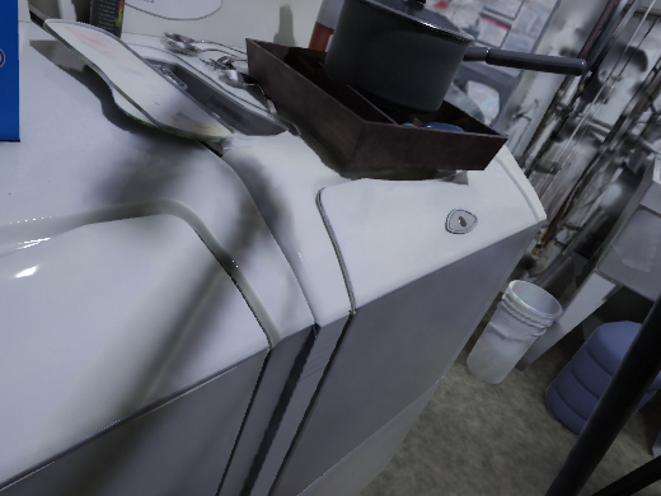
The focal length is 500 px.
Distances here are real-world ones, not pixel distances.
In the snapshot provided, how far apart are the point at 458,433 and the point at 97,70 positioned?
4.994 feet

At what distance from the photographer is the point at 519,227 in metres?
0.871

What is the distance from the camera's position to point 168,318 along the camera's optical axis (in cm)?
36.5

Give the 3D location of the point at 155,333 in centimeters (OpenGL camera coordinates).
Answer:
(-12.6, -6.2, -35.3)

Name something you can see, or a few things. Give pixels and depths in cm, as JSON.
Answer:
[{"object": "black stool", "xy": [637, 481], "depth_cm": 125.4}, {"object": "brown tray", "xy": [369, 135], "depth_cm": 56.5}, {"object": "gray pot", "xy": [408, 56], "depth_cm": 67.0}, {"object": "dispenser lid", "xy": [177, 116], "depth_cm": 51.2}, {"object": "white bucket", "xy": [523, 326], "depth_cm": 177.3}]

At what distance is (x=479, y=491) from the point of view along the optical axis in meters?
1.466

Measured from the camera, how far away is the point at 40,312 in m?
0.304

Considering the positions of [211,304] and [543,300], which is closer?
[211,304]

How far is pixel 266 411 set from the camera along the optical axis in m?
0.515

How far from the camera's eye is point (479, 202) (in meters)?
0.796

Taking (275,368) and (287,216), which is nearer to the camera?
(275,368)

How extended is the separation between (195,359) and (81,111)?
0.280 m

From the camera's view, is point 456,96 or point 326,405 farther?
point 456,96

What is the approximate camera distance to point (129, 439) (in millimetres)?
336

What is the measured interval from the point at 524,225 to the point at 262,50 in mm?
529

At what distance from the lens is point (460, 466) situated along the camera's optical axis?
152.3cm

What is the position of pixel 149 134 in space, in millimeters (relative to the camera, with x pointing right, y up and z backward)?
(-178, 112, -486)

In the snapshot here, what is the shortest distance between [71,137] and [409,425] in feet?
3.508
